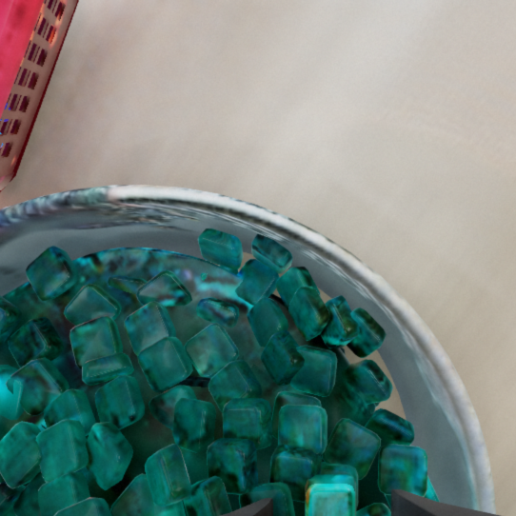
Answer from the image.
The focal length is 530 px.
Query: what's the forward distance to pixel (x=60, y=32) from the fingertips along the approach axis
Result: 62 mm
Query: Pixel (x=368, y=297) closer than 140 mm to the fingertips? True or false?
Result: True
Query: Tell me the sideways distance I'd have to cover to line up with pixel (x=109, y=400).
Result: 75 mm to the left
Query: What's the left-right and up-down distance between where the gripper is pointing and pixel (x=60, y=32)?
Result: 107 mm to the left and 164 mm up
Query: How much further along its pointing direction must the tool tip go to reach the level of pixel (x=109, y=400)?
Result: 22 mm
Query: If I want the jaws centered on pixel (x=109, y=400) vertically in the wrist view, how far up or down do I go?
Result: 28 mm up
